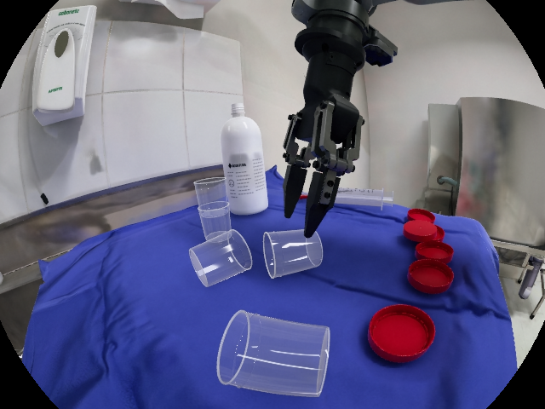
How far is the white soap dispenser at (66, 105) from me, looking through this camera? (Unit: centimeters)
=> 16.8 cm.
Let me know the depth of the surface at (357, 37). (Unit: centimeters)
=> 15.0 cm.
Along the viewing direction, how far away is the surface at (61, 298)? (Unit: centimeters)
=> 13.8 cm.
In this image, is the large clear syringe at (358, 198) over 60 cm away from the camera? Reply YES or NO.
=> NO.
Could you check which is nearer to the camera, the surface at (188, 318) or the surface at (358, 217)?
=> The surface at (188, 318).
